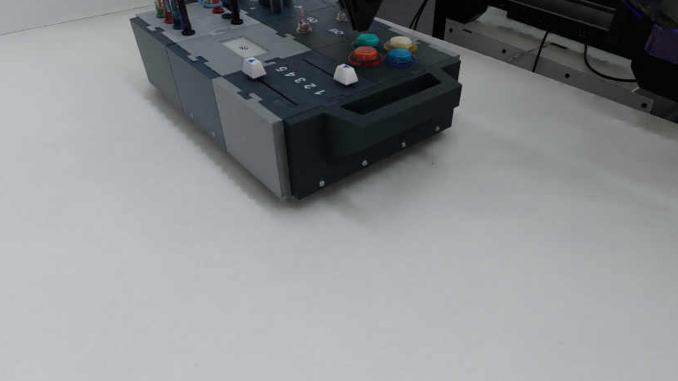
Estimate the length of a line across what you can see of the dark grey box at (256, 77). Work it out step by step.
True span: about 33.8 cm
Edges: (130, 24), (412, 144)
Apparent span = sqrt((412 - 130)^2 + (144 - 24)^2) = 306 px
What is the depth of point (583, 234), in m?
0.397
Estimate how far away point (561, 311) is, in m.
0.333
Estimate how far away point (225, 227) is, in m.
0.389
